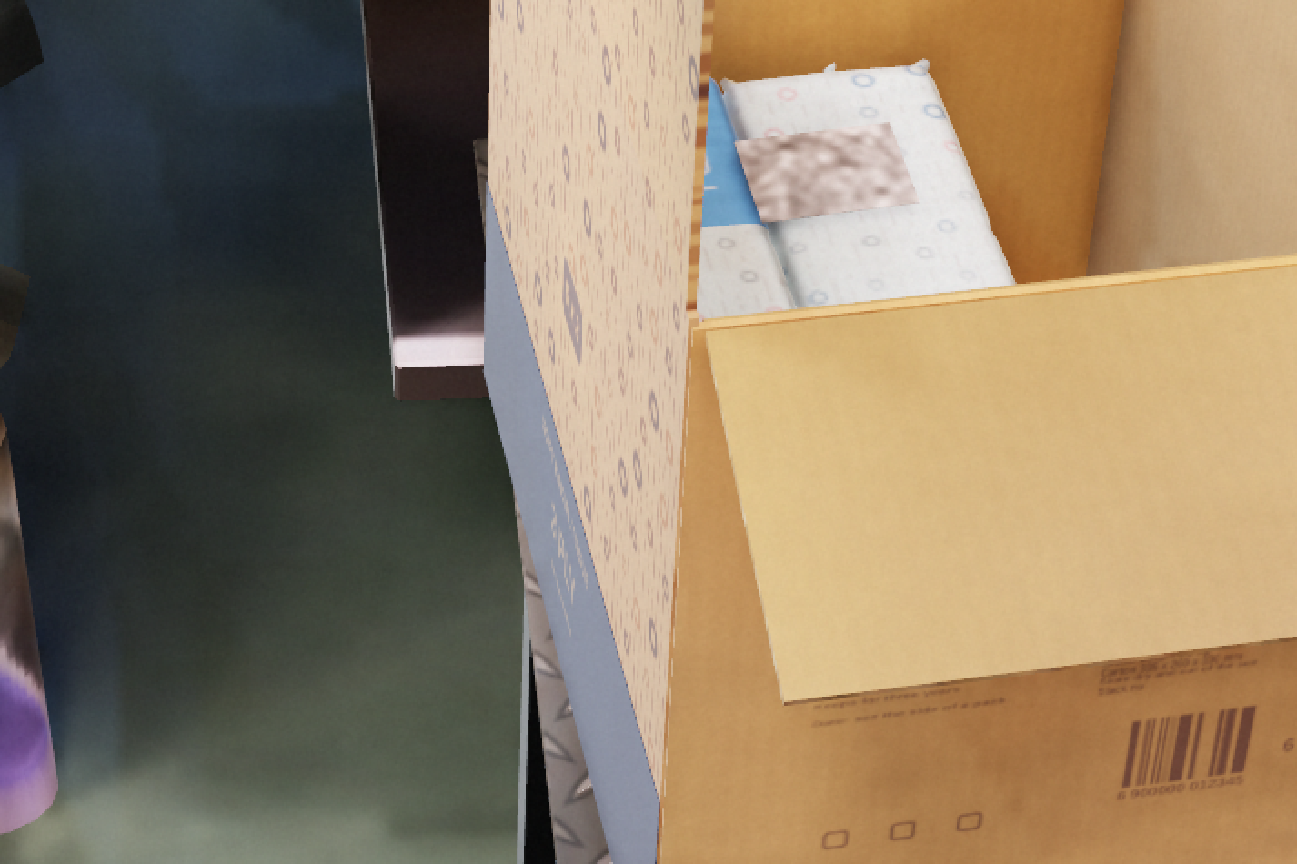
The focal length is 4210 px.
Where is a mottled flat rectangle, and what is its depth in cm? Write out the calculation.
Location: (801, 191)
Opposite edges: (747, 182), (905, 161)
Span in the image = √((905 − 747)² + (182 − 161)²) = 159 px
Real span ≈ 6.2 cm
Depth = focal length × real span ÷ span in the image = 4210 × 6.2 ÷ 159 = 164.2 cm
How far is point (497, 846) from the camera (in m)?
2.16
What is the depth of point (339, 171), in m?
2.56
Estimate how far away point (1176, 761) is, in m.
1.46
